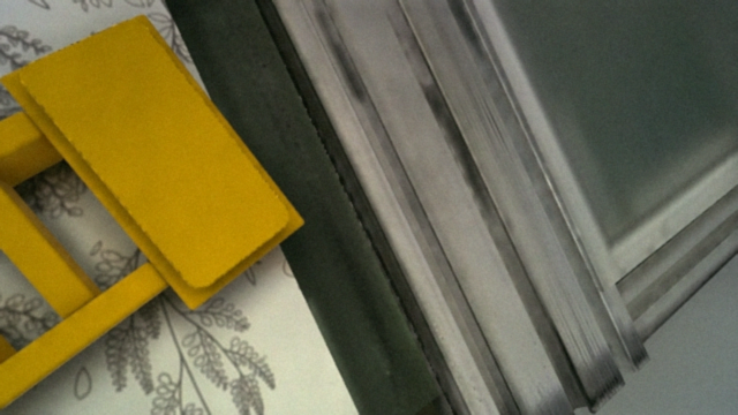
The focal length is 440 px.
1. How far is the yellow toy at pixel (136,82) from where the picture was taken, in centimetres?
Maybe 9.9 centimeters.
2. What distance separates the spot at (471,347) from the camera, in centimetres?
The camera is 16.9 centimeters from the spot at (471,347).
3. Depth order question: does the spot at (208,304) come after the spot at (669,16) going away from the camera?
Nope.
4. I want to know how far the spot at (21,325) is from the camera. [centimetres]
10.4 centimeters from the camera.
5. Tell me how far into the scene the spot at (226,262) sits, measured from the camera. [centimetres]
The spot at (226,262) sits about 10.0 centimeters away.
